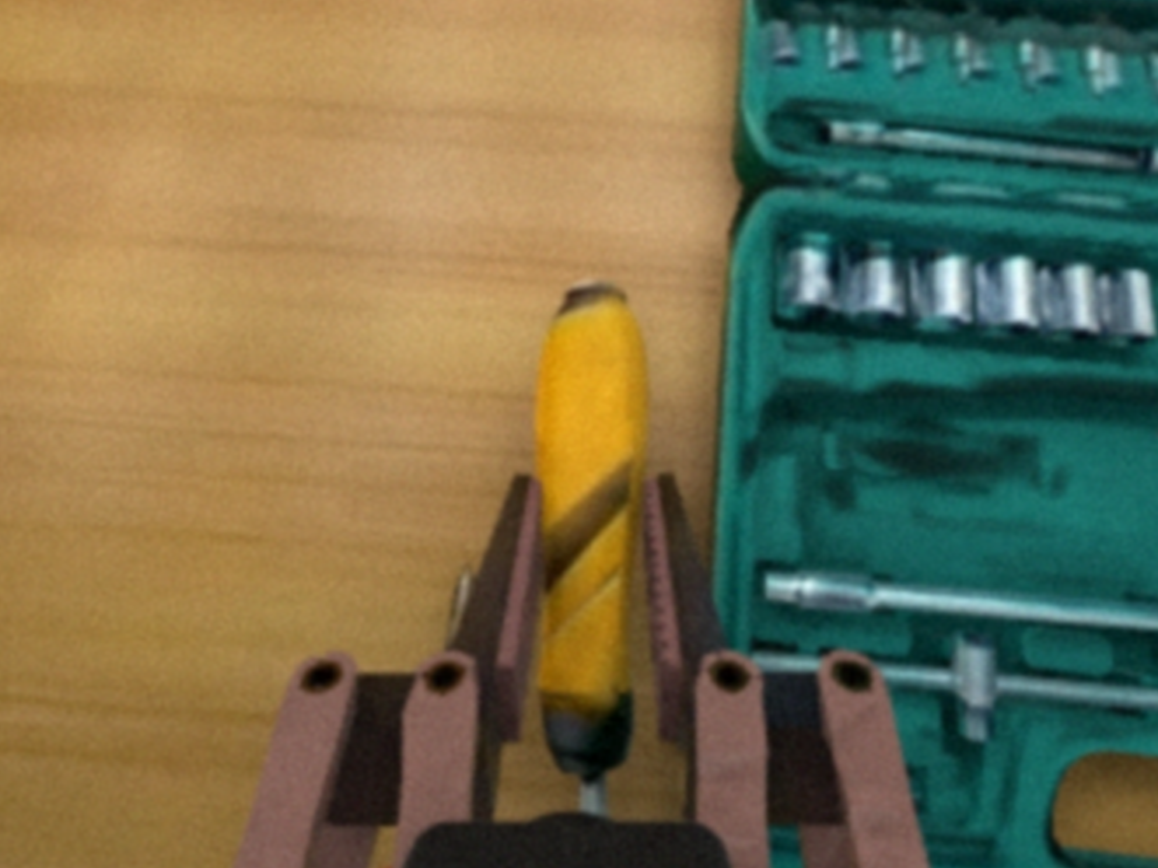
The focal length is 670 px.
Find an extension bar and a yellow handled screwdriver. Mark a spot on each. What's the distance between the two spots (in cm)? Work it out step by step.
Extension bar: at (998, 603), depth: about 17.6 cm
Yellow handled screwdriver: at (599, 488), depth: about 15.3 cm
Difference in the image plane: about 11.0 cm
Depth difference = 17.6 - 15.3 = 2.3 cm
Distance = sqrt(difference in the image plane^2 + depth difference^2) = sqrt(11.0^2 + 2.3^2) = 11.2 cm
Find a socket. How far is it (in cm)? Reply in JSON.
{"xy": [1012, 309], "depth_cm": 19.7}
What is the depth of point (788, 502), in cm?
19.1
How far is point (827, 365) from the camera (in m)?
0.20
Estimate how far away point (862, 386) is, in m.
0.20
